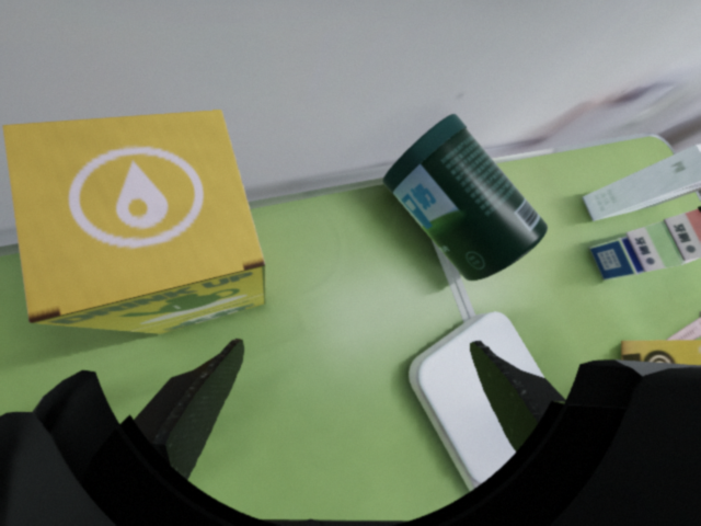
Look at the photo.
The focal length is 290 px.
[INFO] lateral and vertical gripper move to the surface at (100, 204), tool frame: left by 12.0 cm / up by 6.3 cm
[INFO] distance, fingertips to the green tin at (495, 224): 21.0 cm
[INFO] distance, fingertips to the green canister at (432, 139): 22.0 cm
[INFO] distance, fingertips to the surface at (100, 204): 13.6 cm
